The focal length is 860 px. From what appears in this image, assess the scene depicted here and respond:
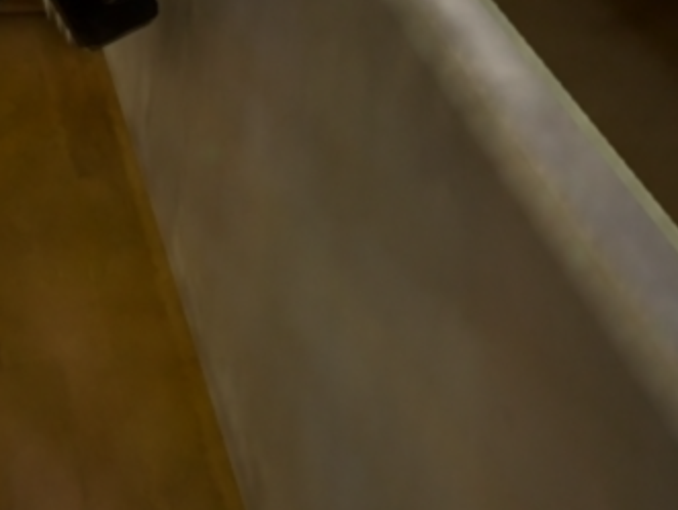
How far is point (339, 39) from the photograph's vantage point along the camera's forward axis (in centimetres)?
13.0

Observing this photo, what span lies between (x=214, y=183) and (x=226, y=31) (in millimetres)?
40

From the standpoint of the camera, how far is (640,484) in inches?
3.26

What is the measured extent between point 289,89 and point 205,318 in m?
0.095

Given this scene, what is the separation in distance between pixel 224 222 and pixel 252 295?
0.075 feet

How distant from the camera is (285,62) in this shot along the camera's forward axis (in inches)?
5.98

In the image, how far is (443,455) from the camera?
0.118 metres

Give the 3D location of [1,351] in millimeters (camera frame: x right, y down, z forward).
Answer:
(-323, 92, 811)

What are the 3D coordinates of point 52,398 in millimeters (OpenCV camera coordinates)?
(-266, 132, 791)

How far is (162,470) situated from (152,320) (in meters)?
0.165

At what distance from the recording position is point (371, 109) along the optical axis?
0.123 meters

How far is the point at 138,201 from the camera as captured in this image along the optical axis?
976mm

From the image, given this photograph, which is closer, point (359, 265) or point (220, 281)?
point (359, 265)

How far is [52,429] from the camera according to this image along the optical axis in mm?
772

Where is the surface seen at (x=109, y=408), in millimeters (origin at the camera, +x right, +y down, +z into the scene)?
(-214, 142, 798)

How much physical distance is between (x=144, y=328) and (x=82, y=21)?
0.690 metres

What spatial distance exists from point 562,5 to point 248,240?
26.3 cm

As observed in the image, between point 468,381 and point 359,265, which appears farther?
point 359,265

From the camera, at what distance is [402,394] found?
0.416 feet

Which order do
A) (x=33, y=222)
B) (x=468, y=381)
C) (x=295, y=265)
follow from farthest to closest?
(x=33, y=222), (x=295, y=265), (x=468, y=381)

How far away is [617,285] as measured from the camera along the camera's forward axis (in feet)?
0.276

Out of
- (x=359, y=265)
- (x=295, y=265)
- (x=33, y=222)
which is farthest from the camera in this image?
(x=33, y=222)
